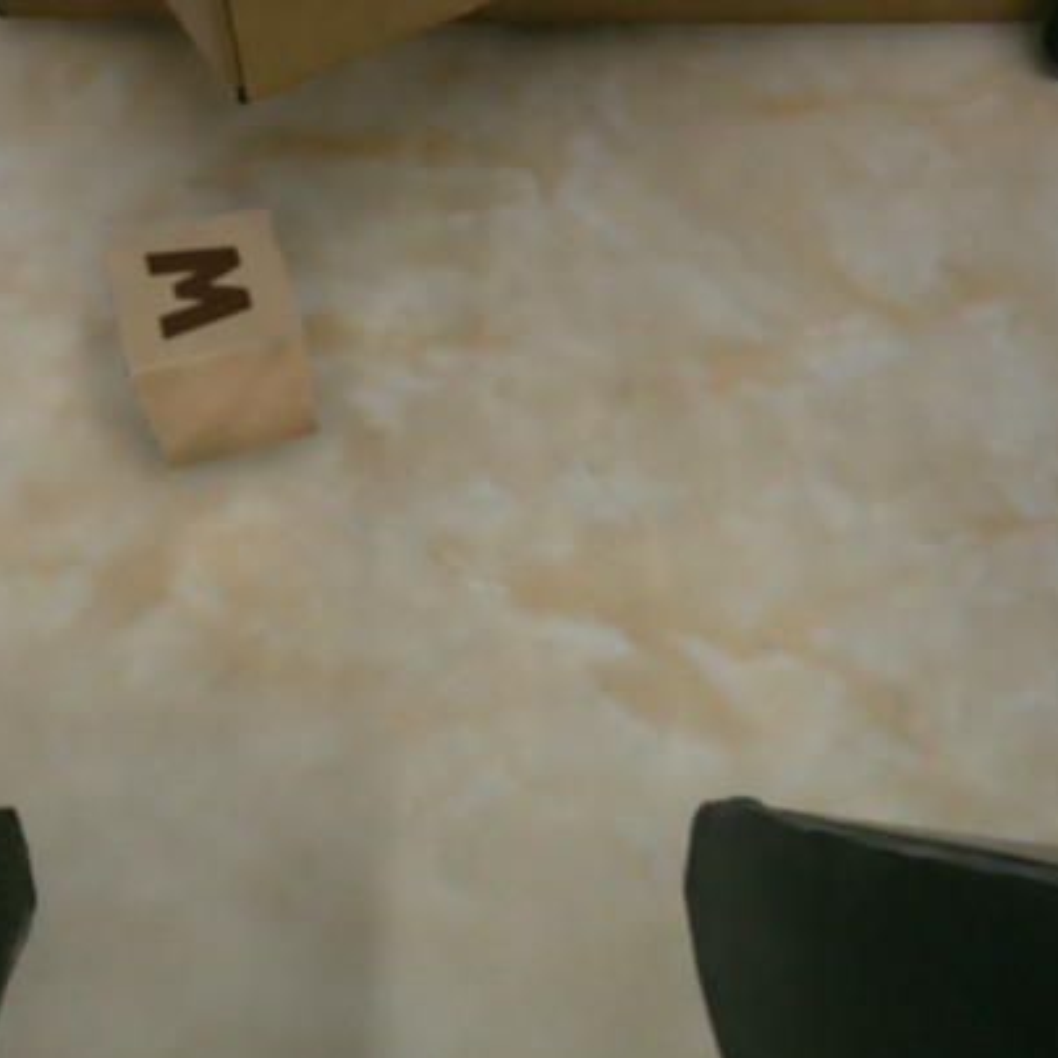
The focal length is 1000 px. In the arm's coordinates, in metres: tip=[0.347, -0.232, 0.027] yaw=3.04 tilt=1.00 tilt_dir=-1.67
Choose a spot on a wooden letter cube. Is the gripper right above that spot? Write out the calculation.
Wooden letter cube: pixel (202, 344)
Where the gripper would land: (385, 896)
Error right in the image ~ -0.031 m
Error up in the image ~ 0.086 m
Image right, in the arm's axes = (cos(yaw), sin(yaw)) = (cos(3.04), sin(3.04)) = (-0.995, 0.101)
Image up, in the arm's axes = (-sin(yaw), cos(yaw)) = (-0.101, -0.995)
Move = error right * image right + error up * image up = -0.031 * (-0.995, 0.101) + 0.086 * (-0.101, -0.995) = (0.022, -0.089) m
New position = tip + move = (0.347, -0.232) + (0.022, -0.089) = (0.369, -0.321) m
Distance to move = sqrt(0.022**2 + (-0.089)**2) = 0.092 m
Lined up (within 0.02 m)? 0.092 >= 0.02, so no
